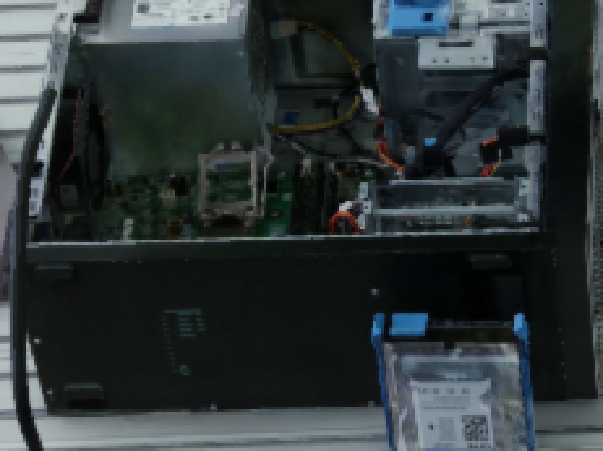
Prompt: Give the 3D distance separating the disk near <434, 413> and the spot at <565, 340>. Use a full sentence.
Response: The actual distance between the disk near <434, 413> and the spot at <565, 340> is close to 0.12 metres.

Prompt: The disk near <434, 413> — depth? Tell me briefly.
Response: The disk near <434, 413> is at a depth of 2.61 metres.

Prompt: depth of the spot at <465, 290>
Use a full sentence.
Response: The camera is separated from the spot at <465, 290> by 2.61 metres.

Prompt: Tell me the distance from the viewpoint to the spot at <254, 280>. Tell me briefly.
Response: The scene depth at the spot at <254, 280> is 2.62 metres.

